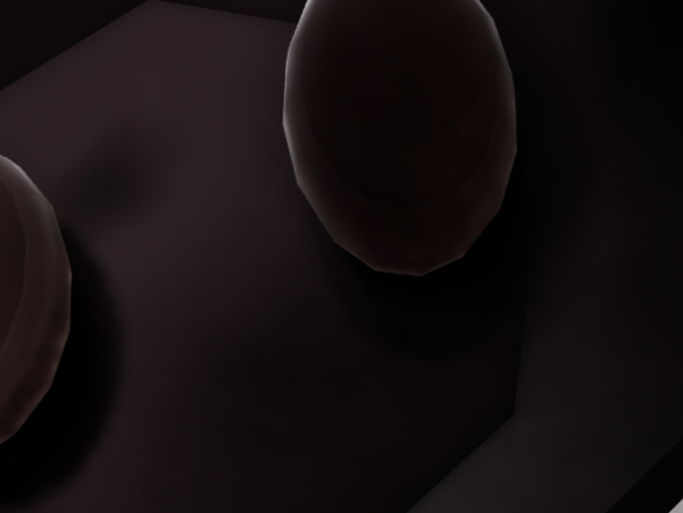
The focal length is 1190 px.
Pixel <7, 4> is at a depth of 10.3 inches.
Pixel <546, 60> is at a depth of 9.4 inches.
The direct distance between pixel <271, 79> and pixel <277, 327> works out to 2.3 inches.
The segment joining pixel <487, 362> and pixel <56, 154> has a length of 4.1 inches.
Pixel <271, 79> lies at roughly 10.6 inches from the camera.
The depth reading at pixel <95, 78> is 10.7 inches.
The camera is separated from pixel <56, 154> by 10.4 inches.
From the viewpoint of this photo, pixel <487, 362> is 9.5 inches away.
